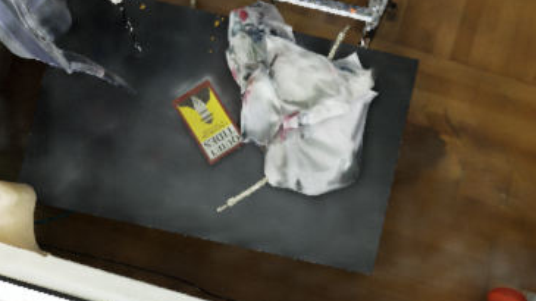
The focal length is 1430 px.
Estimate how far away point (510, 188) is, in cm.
408.2
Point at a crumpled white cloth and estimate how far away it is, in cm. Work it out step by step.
Position in the image: (316, 156)
Opposite edges: (239, 86), (365, 117)
Apparent size = √((365 - 239)² + (117 - 86)²) = 130 px
Physical size ≈ 32.2 cm
Distance from the camera = focal length · physical size / apparent size = 1430 · 32.2 / 130 = 354.2 cm
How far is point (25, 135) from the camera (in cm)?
397.1
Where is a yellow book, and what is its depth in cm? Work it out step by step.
Position in the image: (201, 110)
Opposite edges: (189, 91), (229, 153)
Apparent size = √((229 - 189)² + (153 - 91)²) = 74 px
Physical size ≈ 18.3 cm
Distance from the camera = focal length · physical size / apparent size = 1430 · 18.3 / 74 = 353.6 cm
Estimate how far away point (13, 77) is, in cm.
397.9
